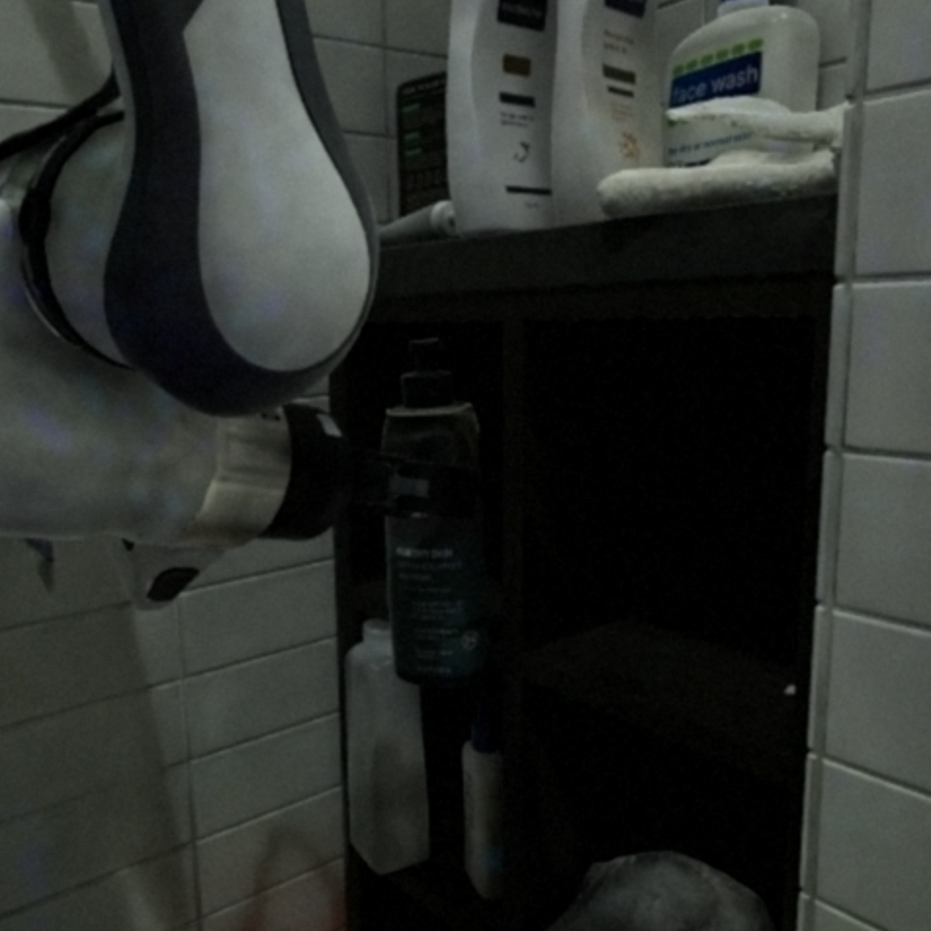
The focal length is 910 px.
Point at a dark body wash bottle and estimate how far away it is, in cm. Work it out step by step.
Position in the image: (419, 599)
Endpoints: (389, 603), (486, 597)
Size in the image = √((486 - 389)² + (603 - 597)²) = 97 px
Physical size ≈ 6.3 cm
Depth = focal length · physical size / size in the image = 910 · 6.3 / 97 = 59.1 cm
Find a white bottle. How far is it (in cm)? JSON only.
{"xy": [589, 118], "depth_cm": 57.8}
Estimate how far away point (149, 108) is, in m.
0.267
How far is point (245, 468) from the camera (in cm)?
41.4
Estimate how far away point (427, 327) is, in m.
0.818
